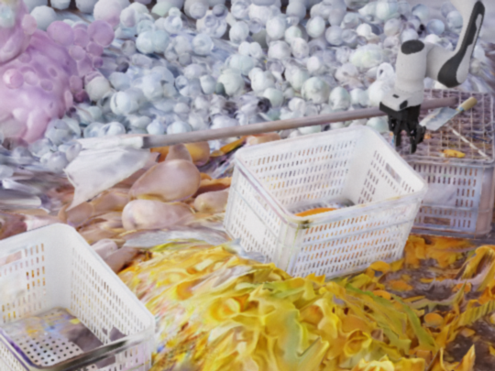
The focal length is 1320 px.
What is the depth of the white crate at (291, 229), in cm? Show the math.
True span ≈ 64.4 cm
Opposite edges: (222, 224), (427, 185)
Span in pixels = sqrt((427 - 222)^2 + (224 - 185)^2) = 209 px
Distance = focal length * true span / span in pixels = 1320 * 64.4 / 209 = 406.7 cm
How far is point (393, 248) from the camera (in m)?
4.161
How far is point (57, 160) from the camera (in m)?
4.314
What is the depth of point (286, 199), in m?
4.226
